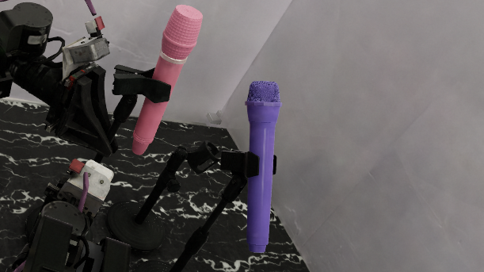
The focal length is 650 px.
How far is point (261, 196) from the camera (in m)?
0.892
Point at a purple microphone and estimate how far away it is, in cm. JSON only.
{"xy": [268, 107], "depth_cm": 88.7}
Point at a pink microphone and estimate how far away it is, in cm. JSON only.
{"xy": [186, 29], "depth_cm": 83.0}
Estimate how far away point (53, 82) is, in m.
0.925
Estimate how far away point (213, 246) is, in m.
1.214
